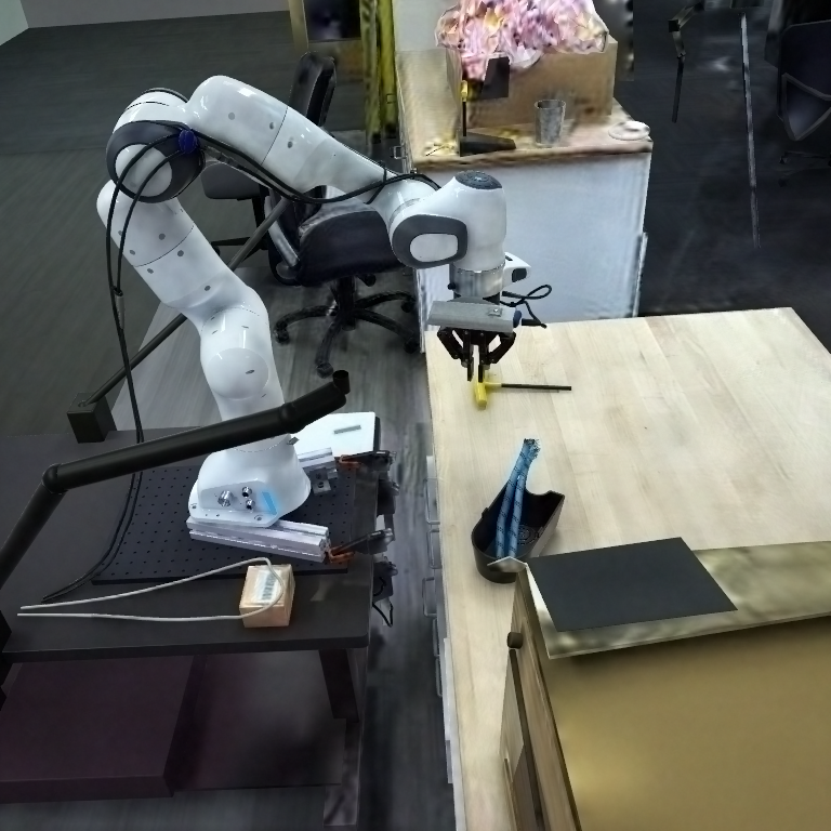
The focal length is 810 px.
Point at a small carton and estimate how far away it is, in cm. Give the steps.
Pixel: (255, 584)
Edges: (243, 587), (278, 595)
Apparent size = sqrt((278 - 243)^2 + (595 - 587)^2) = 36 px
Actual size ≈ 6.3 cm
Distance from the camera = focal length * actual size / apparent size = 810 * 6.3 / 36 = 141.8 cm
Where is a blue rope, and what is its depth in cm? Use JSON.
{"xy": [519, 489], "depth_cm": 127.6}
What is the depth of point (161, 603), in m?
1.397
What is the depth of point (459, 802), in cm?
99.3
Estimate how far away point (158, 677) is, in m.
1.885
